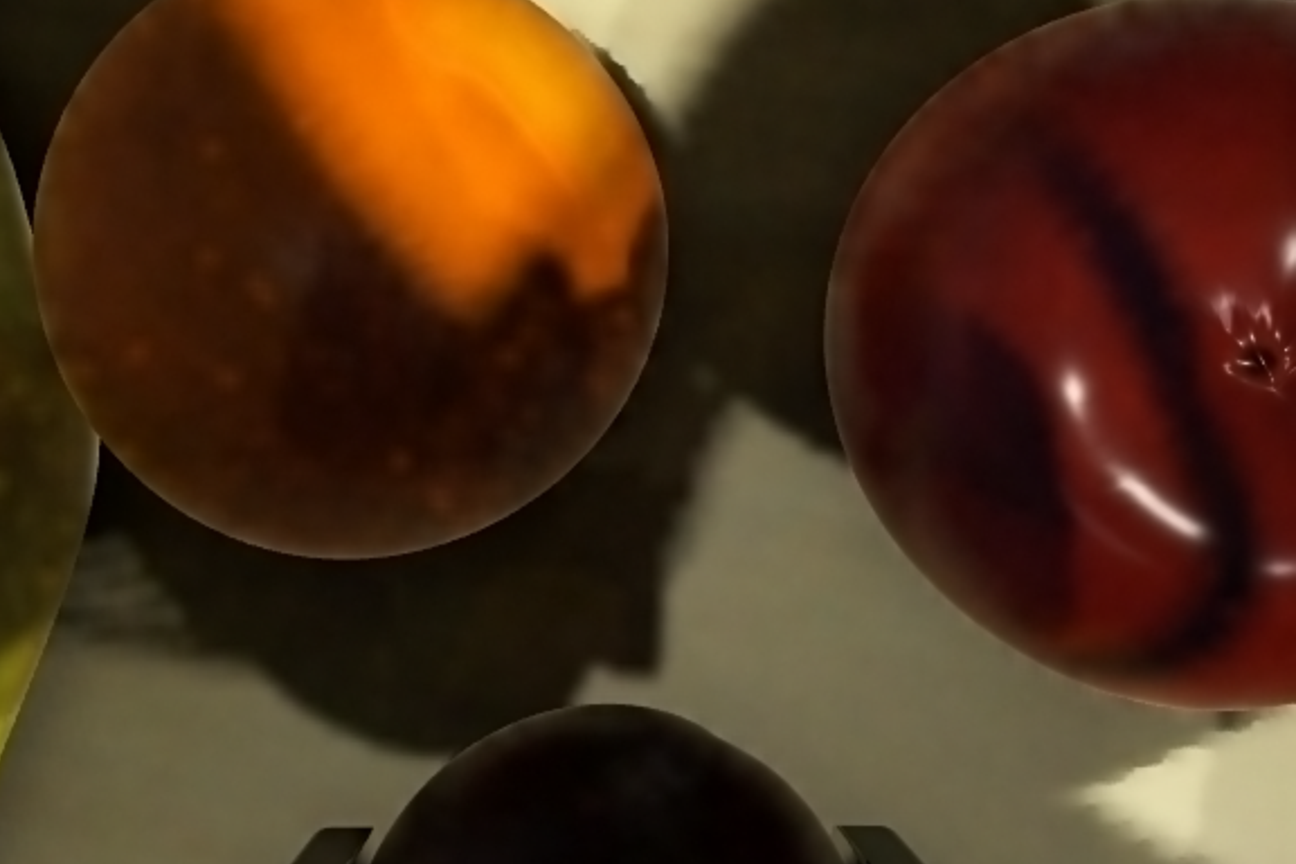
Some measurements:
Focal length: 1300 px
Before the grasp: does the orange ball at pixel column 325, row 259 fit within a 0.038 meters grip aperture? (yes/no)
no
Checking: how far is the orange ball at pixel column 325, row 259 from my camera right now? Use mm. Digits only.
120
